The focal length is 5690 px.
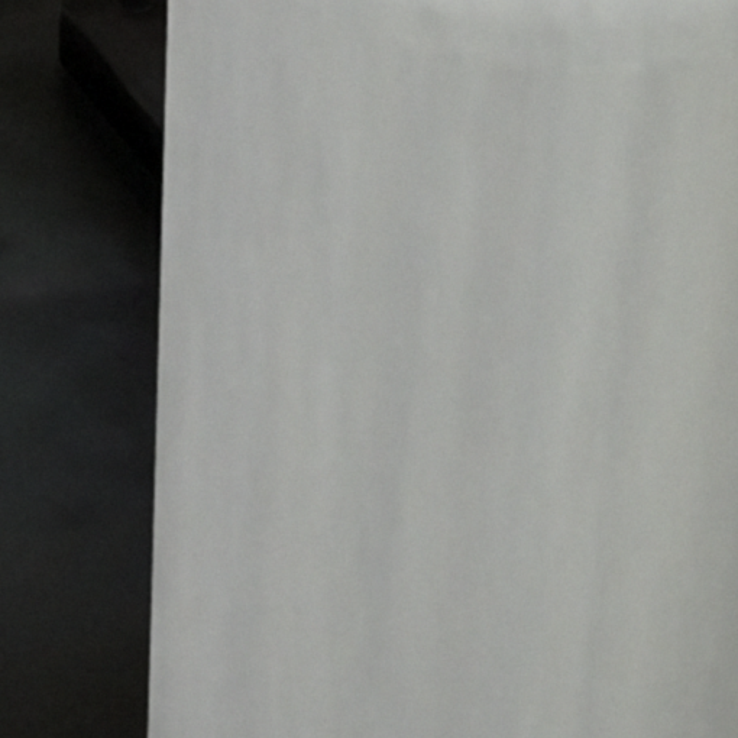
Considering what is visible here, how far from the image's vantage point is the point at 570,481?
66.9 centimetres

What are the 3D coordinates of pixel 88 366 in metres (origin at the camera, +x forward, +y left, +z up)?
(0.913, 0.045, 0.000)

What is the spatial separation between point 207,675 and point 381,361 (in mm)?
64

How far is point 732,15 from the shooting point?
638mm

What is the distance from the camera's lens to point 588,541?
675mm

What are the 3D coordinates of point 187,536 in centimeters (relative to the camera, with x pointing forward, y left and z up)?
(70.5, 2.3, -2.1)

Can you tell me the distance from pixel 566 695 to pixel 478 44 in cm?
9.2

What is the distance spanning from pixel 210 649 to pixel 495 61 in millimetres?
104

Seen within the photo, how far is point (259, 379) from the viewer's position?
677 millimetres

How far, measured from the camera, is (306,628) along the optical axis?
2.268 feet

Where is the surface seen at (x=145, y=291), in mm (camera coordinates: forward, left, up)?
(932, 37, 13)

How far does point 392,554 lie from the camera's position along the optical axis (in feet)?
2.23

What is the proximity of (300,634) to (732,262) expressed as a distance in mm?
75

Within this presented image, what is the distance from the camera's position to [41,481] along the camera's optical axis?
886 millimetres

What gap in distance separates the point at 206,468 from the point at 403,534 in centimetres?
3.1

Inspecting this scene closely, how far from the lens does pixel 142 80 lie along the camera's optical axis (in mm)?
965

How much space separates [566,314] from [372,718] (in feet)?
0.21

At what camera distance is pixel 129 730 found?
2.741 ft
